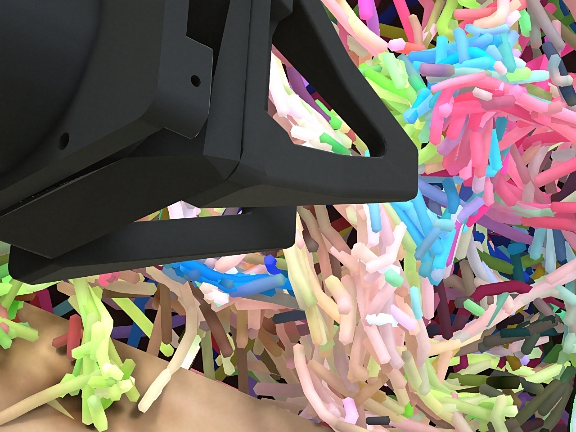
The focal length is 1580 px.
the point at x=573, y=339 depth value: 64.5 cm
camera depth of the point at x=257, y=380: 67.6 cm
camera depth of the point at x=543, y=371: 64.7 cm
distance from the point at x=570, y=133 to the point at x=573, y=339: 10.2 cm
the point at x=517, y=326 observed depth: 65.1 cm
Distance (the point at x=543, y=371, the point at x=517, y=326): 2.1 cm
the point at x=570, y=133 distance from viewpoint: 58.4 cm
